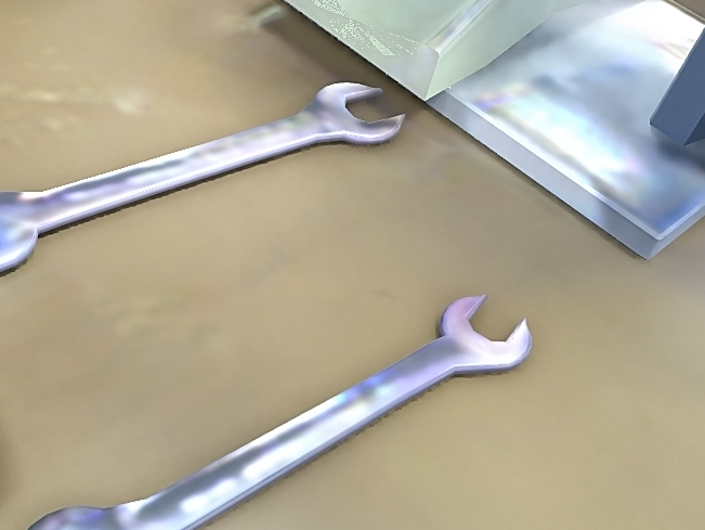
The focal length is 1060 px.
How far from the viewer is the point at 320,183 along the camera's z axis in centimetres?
36.0

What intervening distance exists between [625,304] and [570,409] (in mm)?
54

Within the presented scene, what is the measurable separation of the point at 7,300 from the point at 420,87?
0.555 feet

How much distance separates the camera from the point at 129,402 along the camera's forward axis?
0.279 meters

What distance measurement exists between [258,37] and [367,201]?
9.6 centimetres

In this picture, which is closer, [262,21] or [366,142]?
[366,142]

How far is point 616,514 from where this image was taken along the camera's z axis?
289 millimetres

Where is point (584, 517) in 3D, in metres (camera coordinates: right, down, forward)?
(0.062, 0.068, 0.286)

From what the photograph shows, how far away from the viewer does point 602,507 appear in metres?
0.290

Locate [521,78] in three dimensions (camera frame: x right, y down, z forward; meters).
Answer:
(0.064, -0.071, 0.411)

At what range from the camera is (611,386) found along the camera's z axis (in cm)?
32.3

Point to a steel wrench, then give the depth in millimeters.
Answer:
(25,215), 313 millimeters

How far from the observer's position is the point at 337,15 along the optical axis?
399mm

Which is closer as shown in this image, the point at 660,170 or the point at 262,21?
the point at 660,170

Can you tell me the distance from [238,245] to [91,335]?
5.9 centimetres

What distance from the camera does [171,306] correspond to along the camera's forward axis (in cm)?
30.7

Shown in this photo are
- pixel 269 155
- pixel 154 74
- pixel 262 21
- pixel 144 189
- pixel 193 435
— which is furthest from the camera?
pixel 262 21

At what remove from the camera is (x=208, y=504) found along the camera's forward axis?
25.8 centimetres
